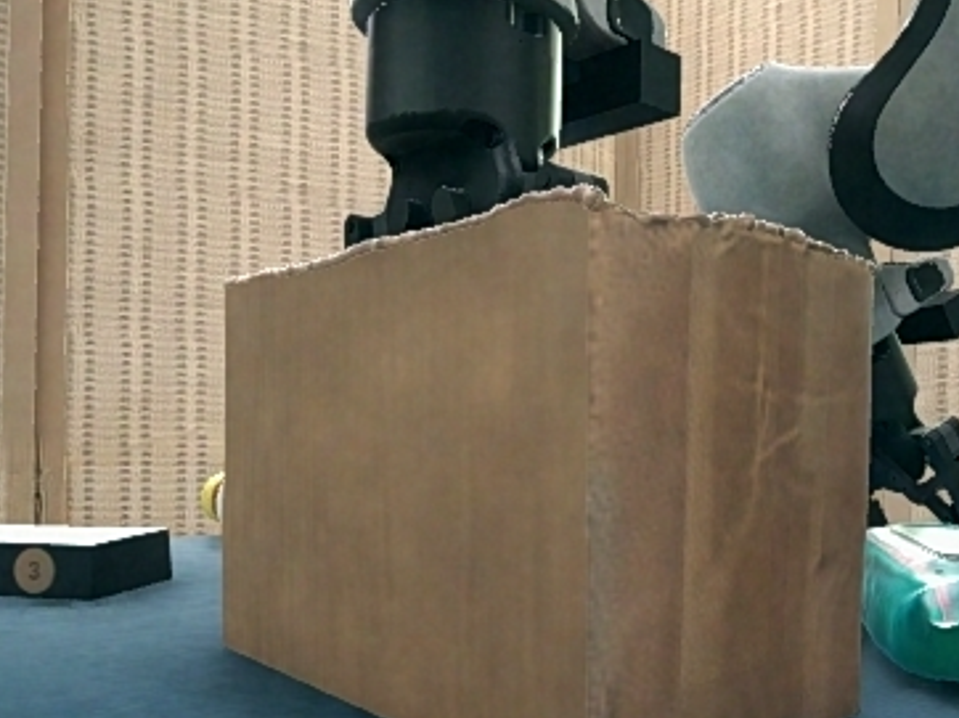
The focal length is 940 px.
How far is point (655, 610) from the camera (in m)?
0.25
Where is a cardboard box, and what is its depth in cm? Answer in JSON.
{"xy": [486, 454], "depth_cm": 26.6}
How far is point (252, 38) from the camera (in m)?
1.21
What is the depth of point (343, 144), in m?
1.25
